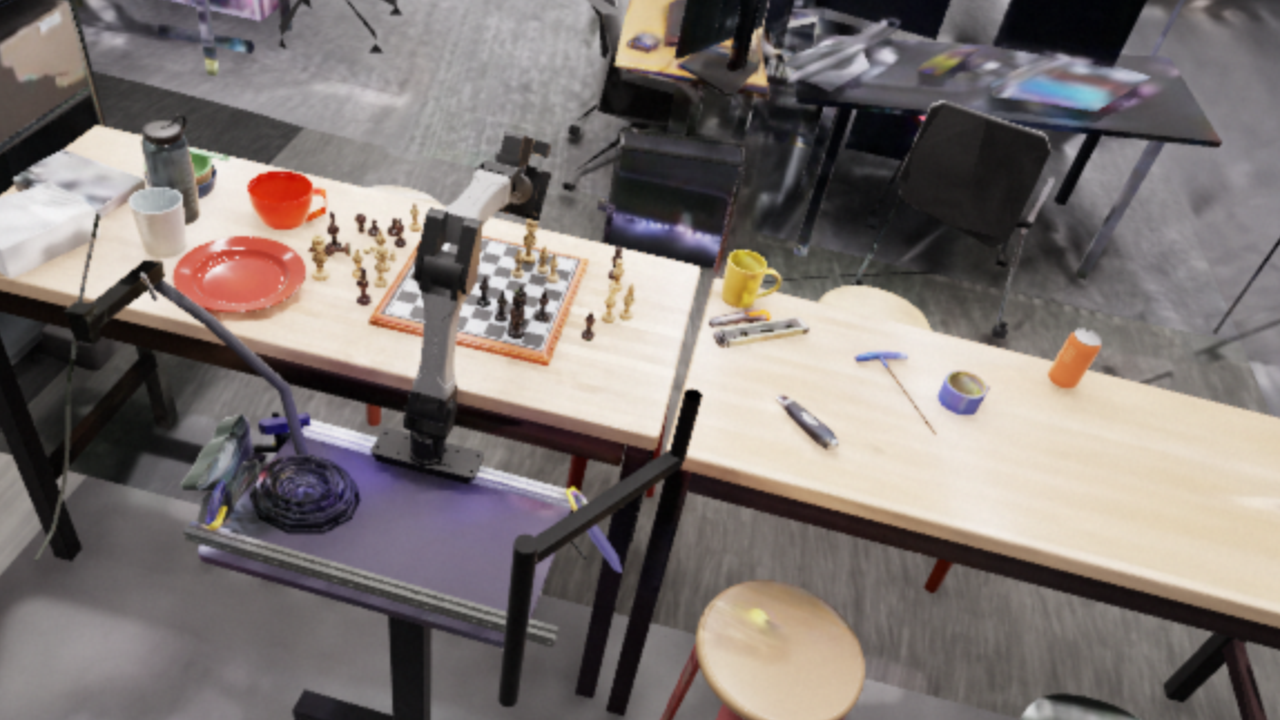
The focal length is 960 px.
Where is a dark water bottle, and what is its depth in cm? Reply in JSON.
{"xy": [159, 159], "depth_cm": 198.0}
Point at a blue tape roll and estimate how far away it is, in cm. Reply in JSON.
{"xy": [973, 391], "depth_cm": 203.2}
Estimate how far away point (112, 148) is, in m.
2.283
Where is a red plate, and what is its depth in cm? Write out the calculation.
Location: (248, 288)
Opposite edges: (172, 274), (305, 274)
Span in the image = 305 - 172 = 133 px
Actual span: about 25.7 cm
Distance from the camera = focal length * actual span / span in the image = 960 * 25.7 / 133 = 185.5 cm
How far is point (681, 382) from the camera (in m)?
3.466
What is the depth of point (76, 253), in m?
1.986
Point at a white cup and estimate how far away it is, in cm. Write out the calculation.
Location: (163, 206)
Opposite edges: (154, 187), (163, 258)
Span in the image = sqrt((163 - 154)^2 + (258 - 187)^2) = 72 px
Actual span: about 14.8 cm
Distance from the camera = focal length * actual span / span in the image = 960 * 14.8 / 72 = 197.3 cm
